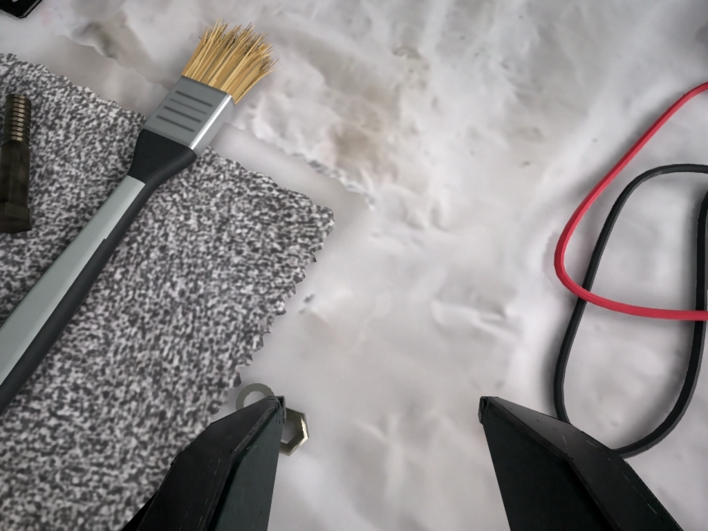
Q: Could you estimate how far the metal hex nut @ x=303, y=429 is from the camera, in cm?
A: 12.7 cm
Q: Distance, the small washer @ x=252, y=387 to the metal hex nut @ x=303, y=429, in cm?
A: 2.2 cm
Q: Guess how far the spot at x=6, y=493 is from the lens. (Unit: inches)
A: 4.8 in
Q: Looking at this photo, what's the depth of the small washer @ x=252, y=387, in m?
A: 0.135 m
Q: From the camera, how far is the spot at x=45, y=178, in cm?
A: 15.9 cm
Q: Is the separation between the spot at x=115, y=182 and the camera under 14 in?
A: yes
